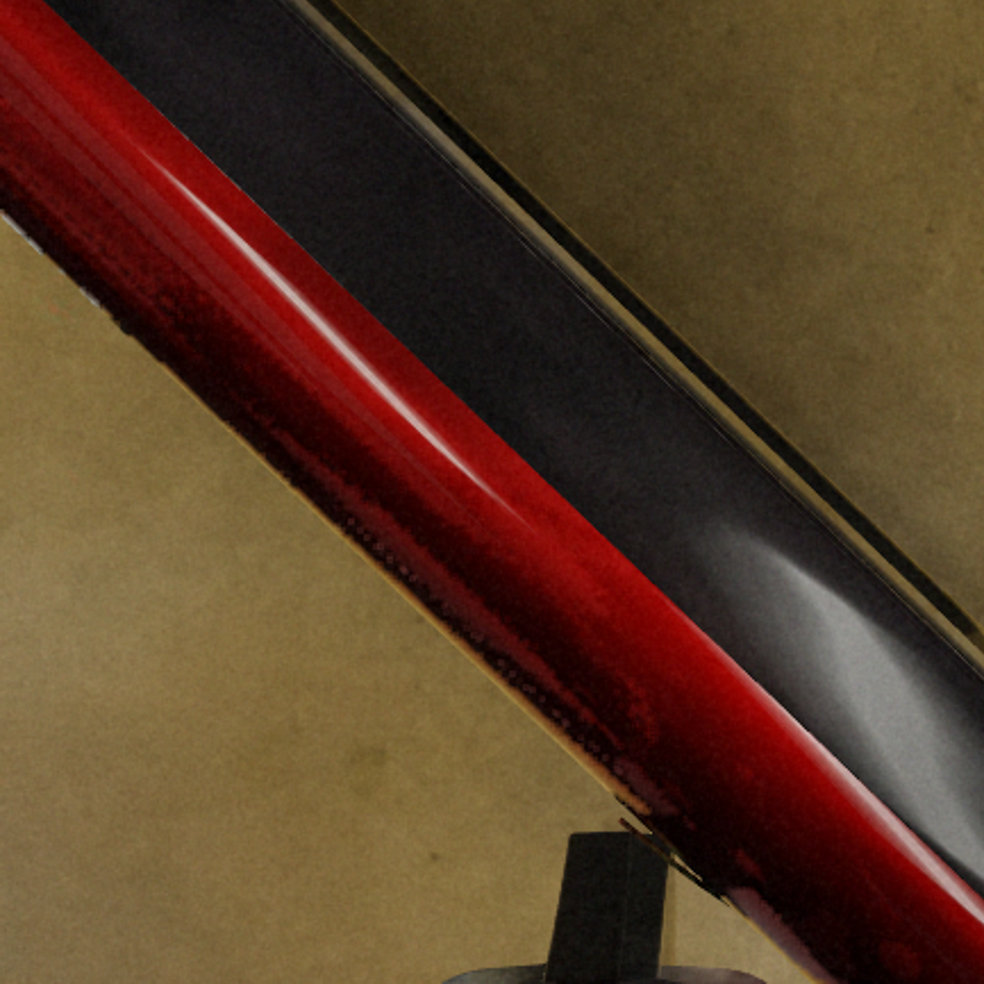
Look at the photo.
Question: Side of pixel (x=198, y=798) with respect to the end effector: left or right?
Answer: left

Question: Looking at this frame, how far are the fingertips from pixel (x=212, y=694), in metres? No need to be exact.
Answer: approx. 0.26 m

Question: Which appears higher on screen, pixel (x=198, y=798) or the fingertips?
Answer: pixel (x=198, y=798)

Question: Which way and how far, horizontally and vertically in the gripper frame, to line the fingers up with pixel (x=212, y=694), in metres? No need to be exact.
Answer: left by 0.11 m, then down by 0.05 m

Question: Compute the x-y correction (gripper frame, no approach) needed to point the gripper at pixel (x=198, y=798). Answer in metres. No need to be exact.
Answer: left by 0.12 m, then down by 0.08 m

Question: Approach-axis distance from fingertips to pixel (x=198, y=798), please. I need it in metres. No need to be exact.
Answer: approx. 0.22 m

